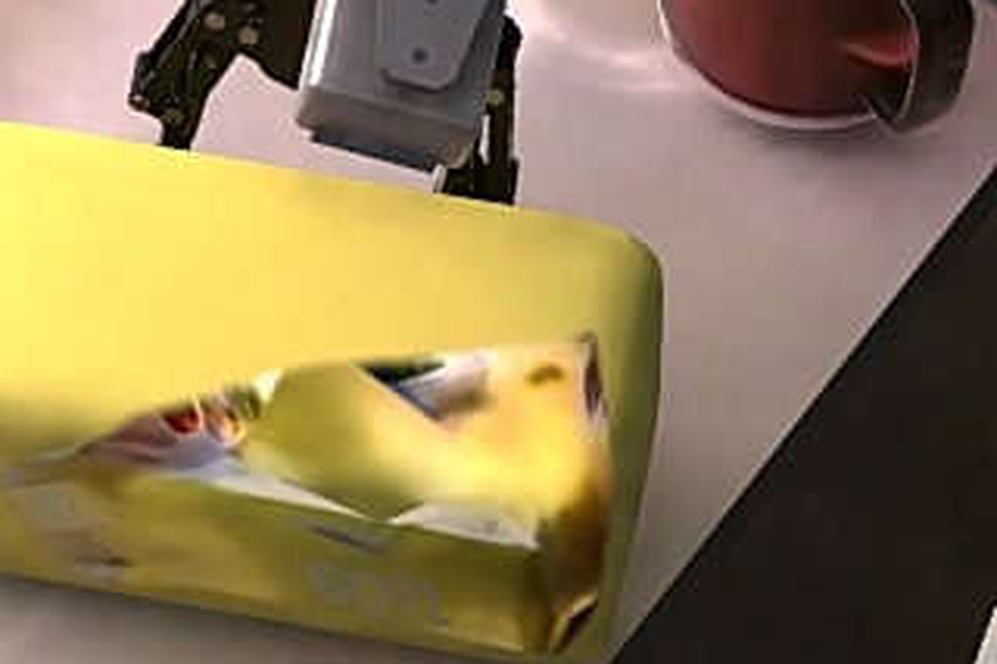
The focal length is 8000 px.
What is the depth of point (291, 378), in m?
2.195
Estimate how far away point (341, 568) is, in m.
2.226
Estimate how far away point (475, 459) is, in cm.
218.2
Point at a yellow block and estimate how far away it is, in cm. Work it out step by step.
Location: (372, 360)
Edge pixels: (229, 610), (307, 171)
Size in pixels = sqrt((307 - 229)^2 + (610 - 171)^2) = 446 px
Actual size: about 13.0 cm
Distance = focal length * actual size / size in pixels = 8000 * 13.0 / 446 = 233.2 cm
